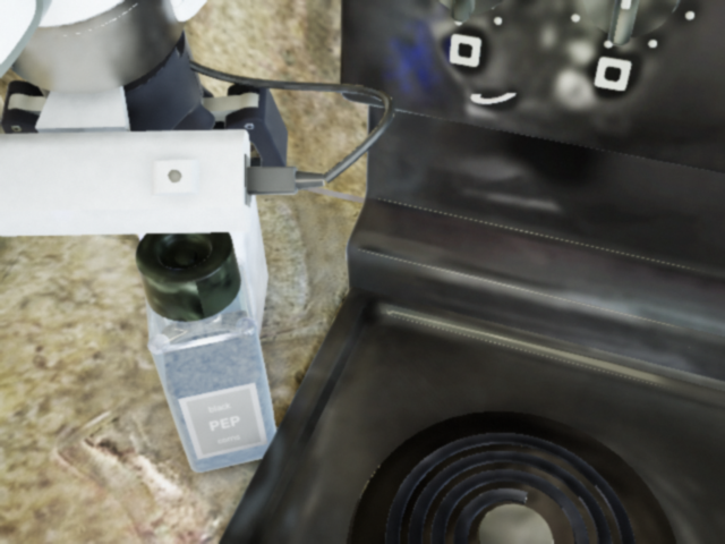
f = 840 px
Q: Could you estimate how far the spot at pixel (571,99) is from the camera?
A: 17.6 inches
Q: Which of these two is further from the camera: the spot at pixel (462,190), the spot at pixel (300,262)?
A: the spot at pixel (300,262)
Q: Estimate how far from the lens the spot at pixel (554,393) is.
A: 21.5 inches
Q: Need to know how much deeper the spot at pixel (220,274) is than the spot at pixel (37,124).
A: 2.5 inches
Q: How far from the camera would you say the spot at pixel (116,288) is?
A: 25.6 inches
